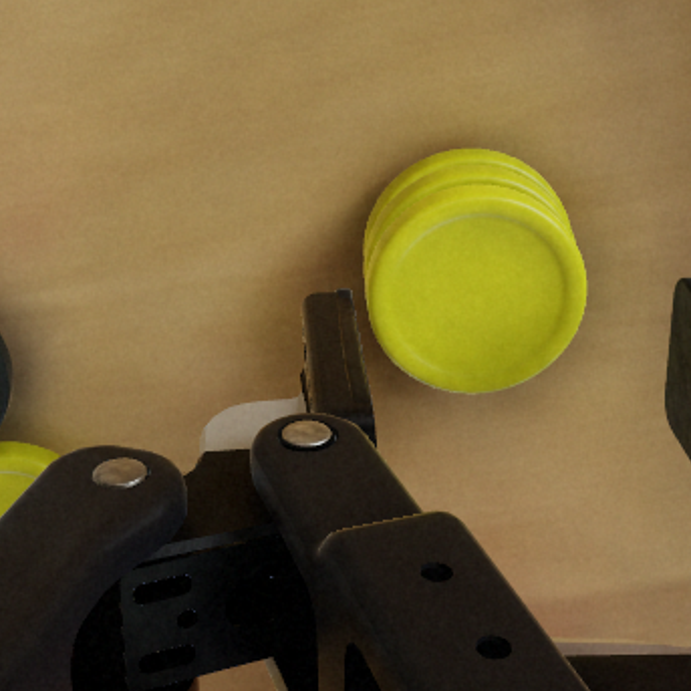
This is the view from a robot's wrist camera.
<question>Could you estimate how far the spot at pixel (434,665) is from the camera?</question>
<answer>Around 0.087 meters.</answer>
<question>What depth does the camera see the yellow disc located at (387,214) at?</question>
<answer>Around 0.183 meters.</answer>
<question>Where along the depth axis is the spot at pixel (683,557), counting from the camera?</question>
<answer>Around 0.226 meters.</answer>
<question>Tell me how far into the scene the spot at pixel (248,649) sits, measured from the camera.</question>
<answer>Around 0.124 meters.</answer>
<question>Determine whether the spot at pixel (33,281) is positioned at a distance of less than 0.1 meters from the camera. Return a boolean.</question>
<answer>False</answer>
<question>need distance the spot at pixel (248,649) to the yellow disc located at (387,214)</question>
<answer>Around 0.078 meters.</answer>
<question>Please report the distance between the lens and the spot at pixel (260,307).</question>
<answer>Around 0.200 meters.</answer>
